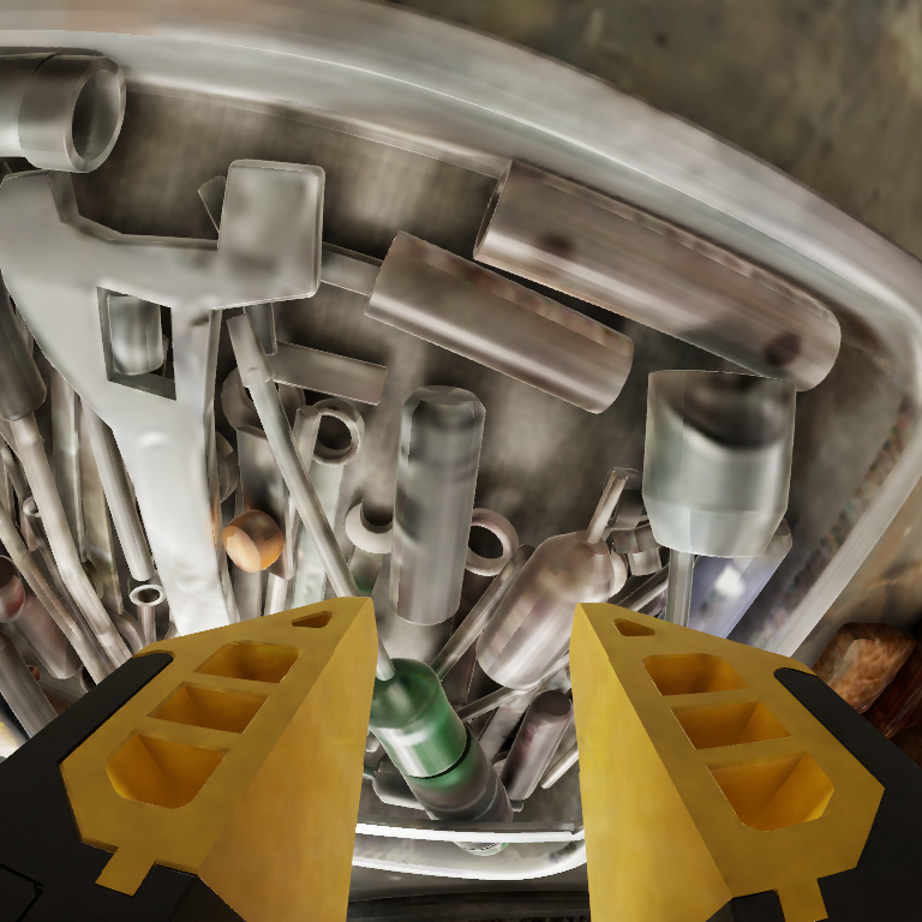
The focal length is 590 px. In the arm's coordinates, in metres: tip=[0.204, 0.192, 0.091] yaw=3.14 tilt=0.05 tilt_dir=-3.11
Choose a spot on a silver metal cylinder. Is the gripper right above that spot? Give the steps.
Silver metal cylinder: at (710, 477)
Spot straight below the gripper: (465, 465)
Offset right in the picture ≈ 0.051 m
Offset up in the picture ≈ 0.010 m (as if seen from straight overhead; perspective puts the point's pixel below the landing spot)
Picture right, in the arm's axes = (cos(yaw), sin(yaw)) = (cos(3.14), sin(3.14)) = (-1.000, 0.002)
Picture up, in the arm's axes = (-sin(yaw), cos(yaw)) = (-0.002, -1.000)
Move = offset right · picture right + offset up · picture up = 0.051 · (-1.000, 0.002) + 0.010 · (-0.002, -1.000) = (-0.051, -0.010) m
Target = tip + move = (0.204, 0.192) + (-0.051, -0.010) = (0.153, 0.182) m
Length of the move = √((-0.051)² + (-0.010)²) = 0.052 m
Lined up (within 0.02 m)? 0.052 ≥ 0.02, so no
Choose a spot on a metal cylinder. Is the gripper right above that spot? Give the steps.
Metal cylinder: at (402, 282)
Spot straight below the gripper: (465, 465)
Offset right in the picture ≈ -0.013 m
Offset up in the picture ≈ 0.044 m
Picture right, in the arm's axes = (cos(yaw), sin(yaw)) = (cos(3.14), sin(3.14)) = (-1.000, 0.002)
Picture up, in the arm's axes = (-sin(yaw), cos(yaw)) = (-0.002, -1.000)
Move = offset right · picture right + offset up · picture up = -0.013 · (-1.000, 0.002) + 0.044 · (-0.002, -1.000) = (0.013, -0.044) m
Target = tip + move = (0.204, 0.192) + (0.013, -0.044) = (0.217, 0.148) m
Length of the move = √(0.013² + (-0.044)²) = 0.046 m
Lined up (within 0.02 m)? 0.046 ≥ 0.02, so no
